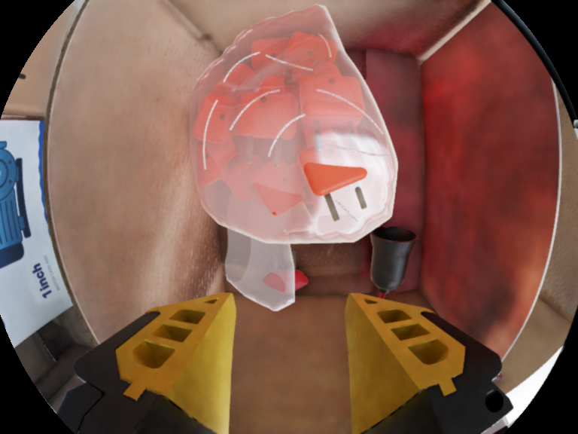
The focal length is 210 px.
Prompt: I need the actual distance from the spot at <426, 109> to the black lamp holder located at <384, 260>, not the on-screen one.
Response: 0.140 m

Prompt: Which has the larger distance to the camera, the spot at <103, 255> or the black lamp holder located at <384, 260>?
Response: The black lamp holder located at <384, 260>

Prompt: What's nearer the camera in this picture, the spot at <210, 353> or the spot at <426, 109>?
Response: The spot at <210, 353>

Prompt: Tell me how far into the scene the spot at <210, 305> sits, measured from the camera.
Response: 0.069 m

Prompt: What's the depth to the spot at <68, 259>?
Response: 0.047 m

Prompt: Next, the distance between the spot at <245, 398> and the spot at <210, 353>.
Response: 0.087 m

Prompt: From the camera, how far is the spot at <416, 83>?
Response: 0.145 m

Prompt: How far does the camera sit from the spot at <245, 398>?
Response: 0.096 m

